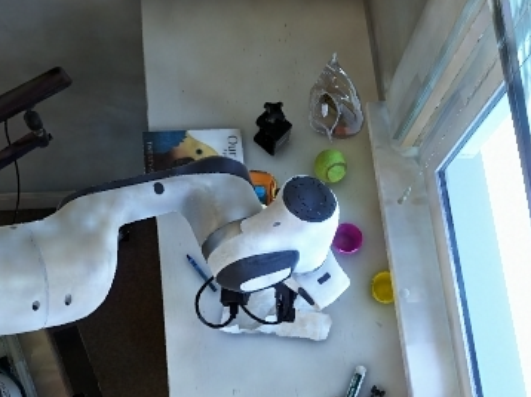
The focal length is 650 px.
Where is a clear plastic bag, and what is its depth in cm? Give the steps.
Location: (328, 80)
Edges: (323, 68), (342, 138)
Apparent size = sqrt((342 - 323)^2 + (138 - 68)^2) = 73 px
True size: about 13.9 cm
Distance from the camera = focal length * true size / apparent size = 650 * 13.9 / 73 = 123.8 cm
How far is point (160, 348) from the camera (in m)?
2.197
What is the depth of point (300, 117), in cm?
130.9
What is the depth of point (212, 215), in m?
0.808
